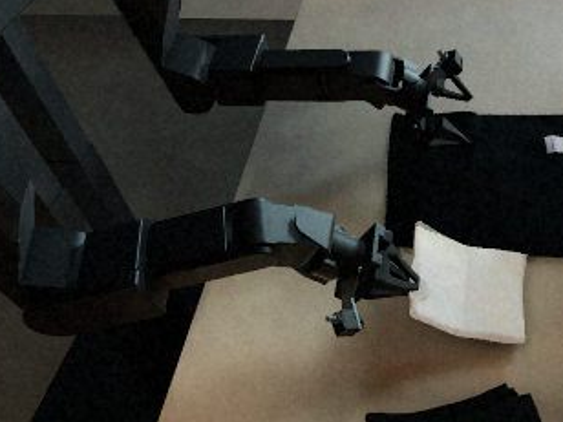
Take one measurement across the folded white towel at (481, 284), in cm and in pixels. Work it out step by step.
Real size ≈ 14.9 cm
Edges: (418, 275), (522, 291)
Size in pixels = √((522 − 418)² + (291 − 275)²) = 105 px
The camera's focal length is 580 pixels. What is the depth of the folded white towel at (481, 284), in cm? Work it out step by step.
Distance = focal length × real size / size in pixels = 580 × 14.9 / 105 = 82.3 cm
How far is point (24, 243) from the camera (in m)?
0.67
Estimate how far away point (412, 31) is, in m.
1.27
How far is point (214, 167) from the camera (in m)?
2.17
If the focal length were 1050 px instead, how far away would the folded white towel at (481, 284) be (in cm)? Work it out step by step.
Distance = focal length × real size / size in pixels = 1050 × 14.9 / 105 = 149.0 cm
